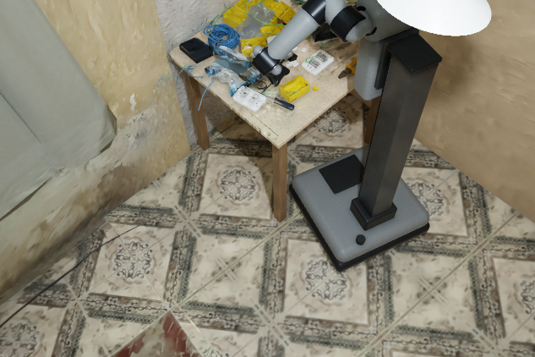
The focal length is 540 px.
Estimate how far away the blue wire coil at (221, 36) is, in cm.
231.7
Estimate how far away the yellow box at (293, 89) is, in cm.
225.6
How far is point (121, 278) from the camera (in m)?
2.584
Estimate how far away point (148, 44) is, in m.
2.252
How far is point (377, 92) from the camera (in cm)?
186.9
